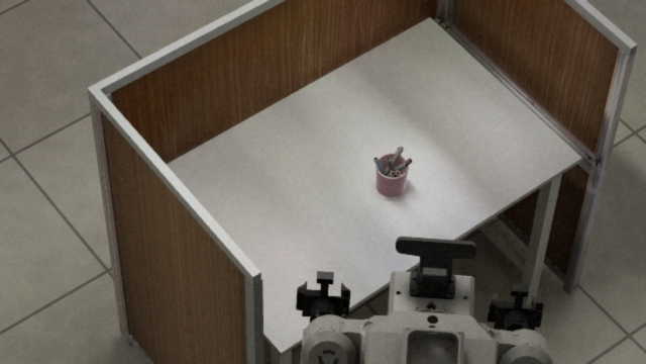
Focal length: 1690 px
Operator: Checking: how far is the surface at 631,161 from my camera right now? Answer in a sentence.
Robot: The camera is 5.87 m from the surface at 631,161.
Operator: Give the depth of the pink pen holder cup at 389,190 relative to the camera. Tell me briefly.
Robot: Estimated at 4.79 m.
Operator: Judge whether the surface at 120,360 lies more than 10 m away from the camera.
Robot: no
Operator: At what distance from the camera does the surface at 429,69 appear? Answer in a sentence.
Robot: The camera is 5.12 m from the surface at 429,69.
